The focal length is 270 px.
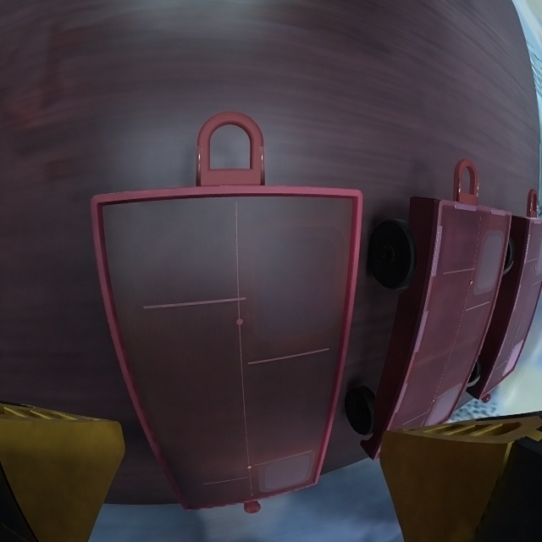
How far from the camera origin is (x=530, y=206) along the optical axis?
12.9cm

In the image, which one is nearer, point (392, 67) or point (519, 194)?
point (392, 67)

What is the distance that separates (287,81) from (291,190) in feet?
0.227

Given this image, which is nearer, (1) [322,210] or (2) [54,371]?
(1) [322,210]

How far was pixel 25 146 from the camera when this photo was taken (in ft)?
0.238

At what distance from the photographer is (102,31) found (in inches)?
2.64

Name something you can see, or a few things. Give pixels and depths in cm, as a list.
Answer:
- red carriage (233,381): 8.1 cm

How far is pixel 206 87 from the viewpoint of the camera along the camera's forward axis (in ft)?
0.296

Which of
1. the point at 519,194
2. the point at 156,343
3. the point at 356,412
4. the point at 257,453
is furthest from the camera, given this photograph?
the point at 519,194

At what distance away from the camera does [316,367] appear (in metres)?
0.089

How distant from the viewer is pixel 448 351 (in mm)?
117

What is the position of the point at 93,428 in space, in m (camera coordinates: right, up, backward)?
(-0.056, -0.050, -0.063)

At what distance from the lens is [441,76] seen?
0.387 ft

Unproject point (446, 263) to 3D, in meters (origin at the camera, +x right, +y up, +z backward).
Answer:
(0.073, 0.003, -0.097)

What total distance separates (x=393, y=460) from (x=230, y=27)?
0.178 meters

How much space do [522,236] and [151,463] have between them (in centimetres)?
28.8

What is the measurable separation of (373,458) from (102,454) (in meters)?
0.142

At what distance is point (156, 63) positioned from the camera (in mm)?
81
